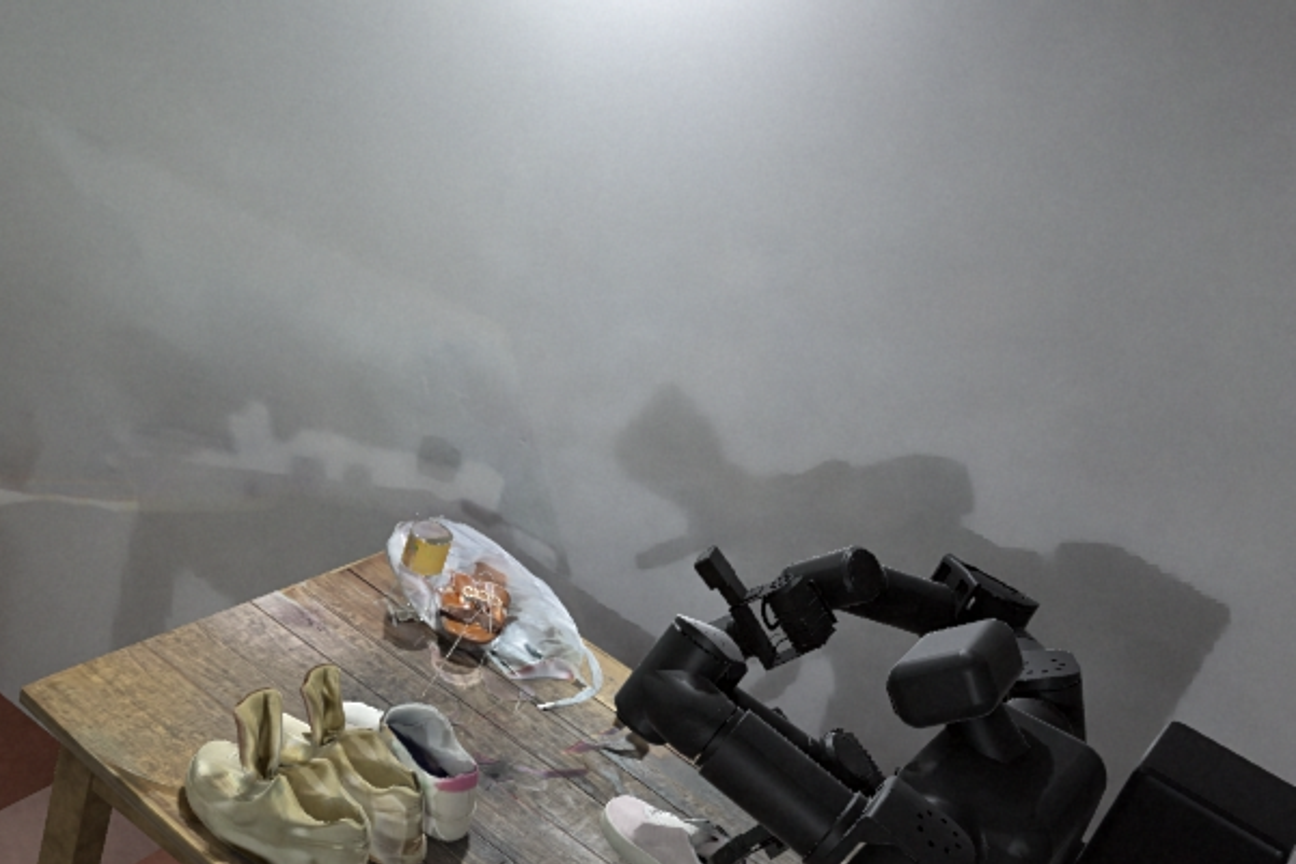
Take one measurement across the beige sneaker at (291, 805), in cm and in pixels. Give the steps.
Actual size ≈ 15.6 cm
Endpoints: (234, 848), (338, 772)
Size in the image = √((338 − 234)² + (848 − 772)²) = 129 px
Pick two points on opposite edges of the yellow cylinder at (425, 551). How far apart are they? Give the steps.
Actual size ≈ 16.8 cm
Endpoints: (402, 620), (438, 515)
Size in the image = √((438 − 402)² + (620 − 515)²) = 111 px
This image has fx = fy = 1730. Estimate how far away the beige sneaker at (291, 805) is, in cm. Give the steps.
Distance from the camera = focal length × actual size / size in the image = 1730 × 15.6 / 129 = 209.2 cm
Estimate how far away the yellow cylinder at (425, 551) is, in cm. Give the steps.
Distance from the camera = focal length × actual size / size in the image = 1730 × 16.8 / 111 = 261.8 cm
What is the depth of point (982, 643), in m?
1.837
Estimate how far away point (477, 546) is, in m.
2.685
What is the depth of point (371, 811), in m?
2.121
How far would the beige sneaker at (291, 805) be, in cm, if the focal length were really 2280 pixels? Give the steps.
Distance from the camera = focal length × actual size / size in the image = 2280 × 15.6 / 129 = 275.7 cm
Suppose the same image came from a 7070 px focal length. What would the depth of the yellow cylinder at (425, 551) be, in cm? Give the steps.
Distance from the camera = focal length × actual size / size in the image = 7070 × 16.8 / 111 = 1070.1 cm
